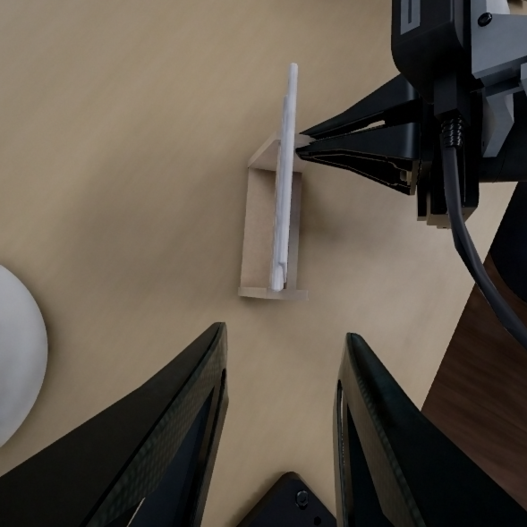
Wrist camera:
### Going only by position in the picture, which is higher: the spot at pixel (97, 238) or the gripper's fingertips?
the spot at pixel (97, 238)

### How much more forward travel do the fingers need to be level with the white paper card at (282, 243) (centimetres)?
around 3.9 cm

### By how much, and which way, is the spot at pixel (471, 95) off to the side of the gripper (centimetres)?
right by 8.7 cm

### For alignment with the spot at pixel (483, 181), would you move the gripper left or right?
right

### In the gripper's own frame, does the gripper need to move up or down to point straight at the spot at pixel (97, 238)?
down

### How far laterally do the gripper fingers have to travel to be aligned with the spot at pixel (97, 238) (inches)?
left by 5.4 in

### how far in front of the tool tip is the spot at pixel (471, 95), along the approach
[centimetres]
around 12.3 cm

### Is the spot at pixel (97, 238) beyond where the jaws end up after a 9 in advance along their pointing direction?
no

